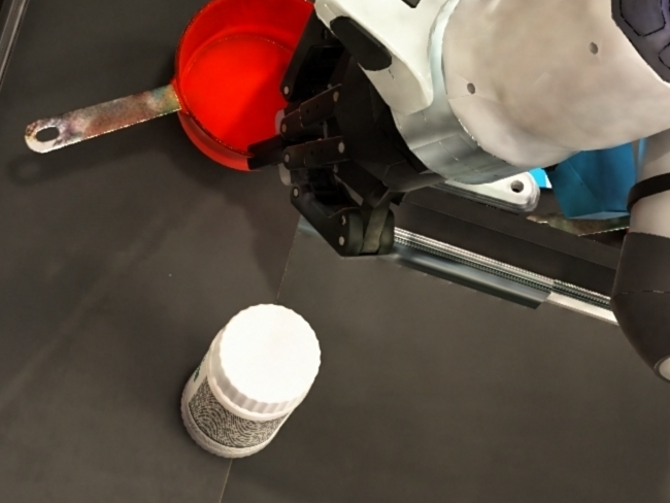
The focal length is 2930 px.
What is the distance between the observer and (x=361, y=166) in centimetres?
140.3

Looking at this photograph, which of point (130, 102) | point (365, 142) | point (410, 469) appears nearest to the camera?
point (365, 142)

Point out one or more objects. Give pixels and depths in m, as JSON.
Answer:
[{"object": "white bottle", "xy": [231, 433], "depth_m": 1.465}]

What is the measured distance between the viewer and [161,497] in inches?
58.92

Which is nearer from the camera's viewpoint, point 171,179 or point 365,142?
point 365,142

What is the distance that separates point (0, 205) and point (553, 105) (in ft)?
1.303

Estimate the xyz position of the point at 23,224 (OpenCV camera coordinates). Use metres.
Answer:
(-0.162, -0.014, 1.526)

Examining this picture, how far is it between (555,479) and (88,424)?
1.004 metres

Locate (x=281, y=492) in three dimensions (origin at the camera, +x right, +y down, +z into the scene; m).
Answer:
(-0.043, 0.197, 2.398)

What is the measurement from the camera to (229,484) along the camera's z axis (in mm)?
2391

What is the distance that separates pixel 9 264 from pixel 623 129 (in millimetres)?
413

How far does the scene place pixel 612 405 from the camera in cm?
248.0

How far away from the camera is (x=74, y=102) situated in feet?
5.094

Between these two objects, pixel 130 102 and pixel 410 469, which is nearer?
pixel 130 102

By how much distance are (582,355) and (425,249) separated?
2.713 ft

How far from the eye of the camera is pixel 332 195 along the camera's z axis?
145.3 cm

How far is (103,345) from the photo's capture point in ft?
4.970

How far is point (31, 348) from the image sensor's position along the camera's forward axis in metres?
1.507
